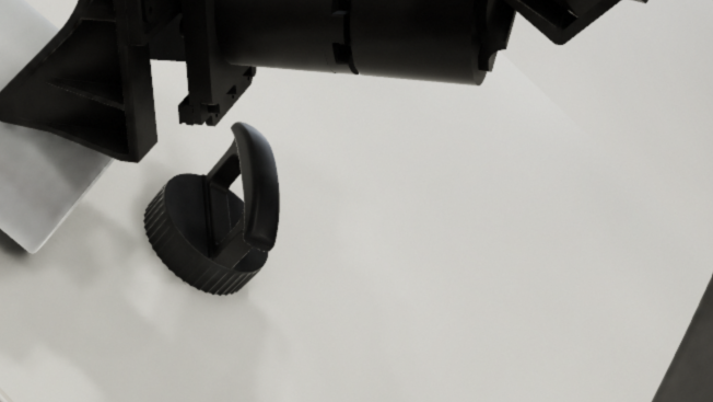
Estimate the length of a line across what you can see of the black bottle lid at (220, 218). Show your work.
Actual span ≈ 7.8 cm
Edge pixels: (169, 270), (275, 164)
Span in pixels = √((275 − 169)² + (270 − 164)²) = 150 px
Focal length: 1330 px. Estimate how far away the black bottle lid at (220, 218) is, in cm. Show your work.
Distance from the camera = focal length × actual span ÷ span in pixels = 1330 × 7.8 ÷ 150 = 69.2 cm
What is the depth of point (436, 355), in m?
0.80
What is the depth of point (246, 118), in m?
0.86
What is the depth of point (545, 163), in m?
1.09
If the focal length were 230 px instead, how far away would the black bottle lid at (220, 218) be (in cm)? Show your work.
Distance from the camera = focal length × actual span ÷ span in pixels = 230 × 7.8 ÷ 150 = 12.0 cm
